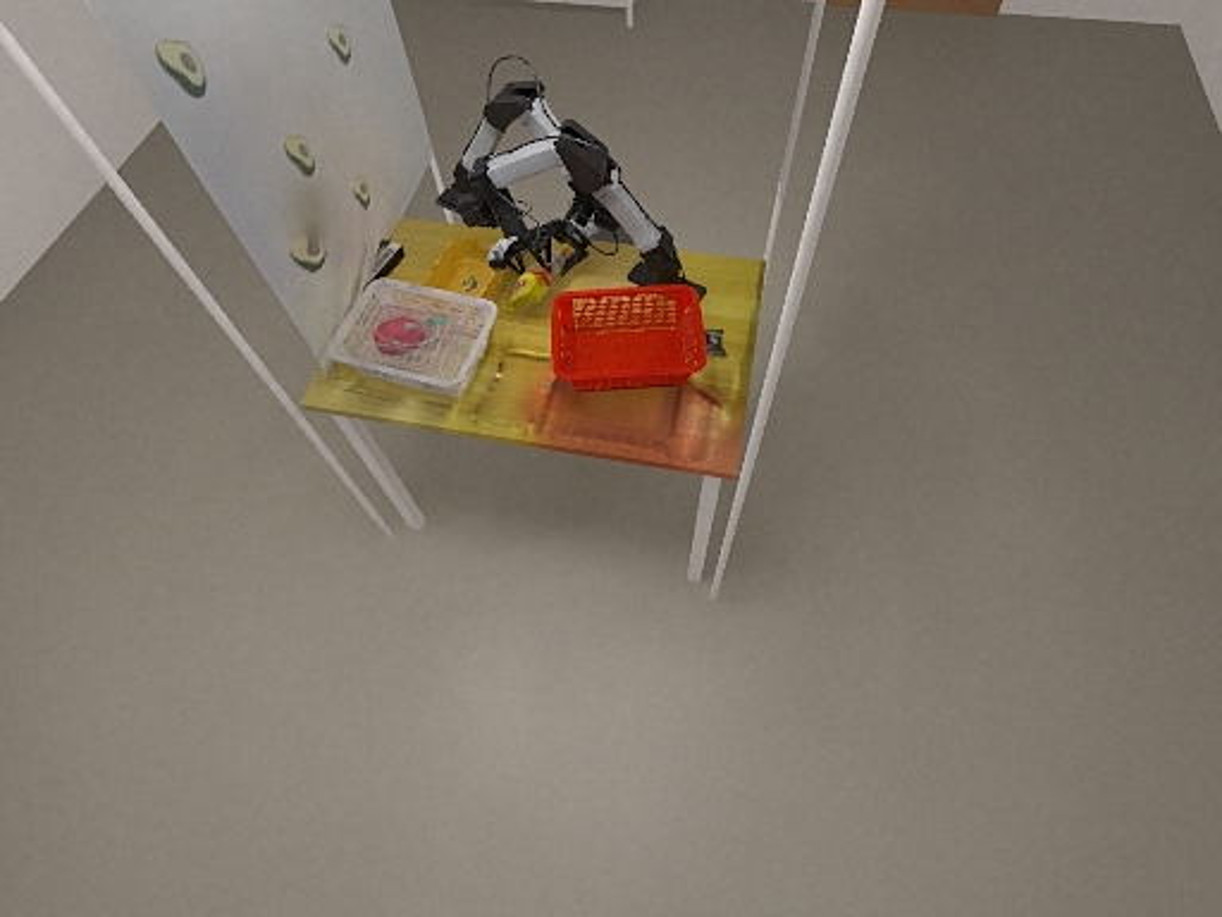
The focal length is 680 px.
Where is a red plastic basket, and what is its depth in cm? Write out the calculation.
Pixel: (633, 364)
Endpoints: (551, 343), (703, 333)
Apparent size = √((703 - 551)² + (343 - 333)²) = 152 px
Physical size ≈ 33.5 cm
Distance from the camera = focal length × physical size / apparent size = 680 × 33.5 / 152 = 149.9 cm
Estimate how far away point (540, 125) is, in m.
1.53
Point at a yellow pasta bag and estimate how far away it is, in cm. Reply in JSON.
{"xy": [531, 285], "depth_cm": 159.6}
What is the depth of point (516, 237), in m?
1.57
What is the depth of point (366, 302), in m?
1.59
